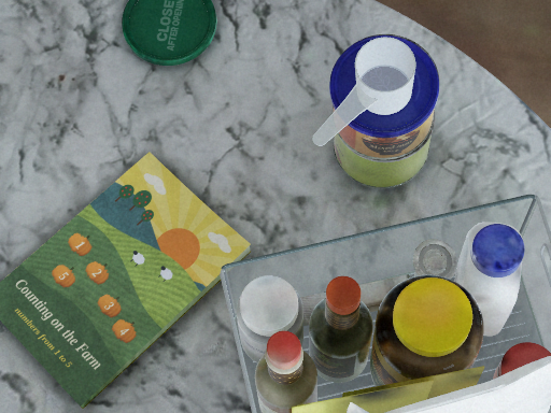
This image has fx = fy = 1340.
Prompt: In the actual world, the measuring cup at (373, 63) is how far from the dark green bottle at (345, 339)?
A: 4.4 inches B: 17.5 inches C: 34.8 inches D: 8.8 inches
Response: D

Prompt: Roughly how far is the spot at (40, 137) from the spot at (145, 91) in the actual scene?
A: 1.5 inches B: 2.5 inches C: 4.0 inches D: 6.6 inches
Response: C

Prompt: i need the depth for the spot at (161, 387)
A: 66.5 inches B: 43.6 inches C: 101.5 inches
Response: B

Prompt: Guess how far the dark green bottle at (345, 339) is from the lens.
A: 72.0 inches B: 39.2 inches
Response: B

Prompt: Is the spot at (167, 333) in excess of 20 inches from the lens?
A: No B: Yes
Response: B

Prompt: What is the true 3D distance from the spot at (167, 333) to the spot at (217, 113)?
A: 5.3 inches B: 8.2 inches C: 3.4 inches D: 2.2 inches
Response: B

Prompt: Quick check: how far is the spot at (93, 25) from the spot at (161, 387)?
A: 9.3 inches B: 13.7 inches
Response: B

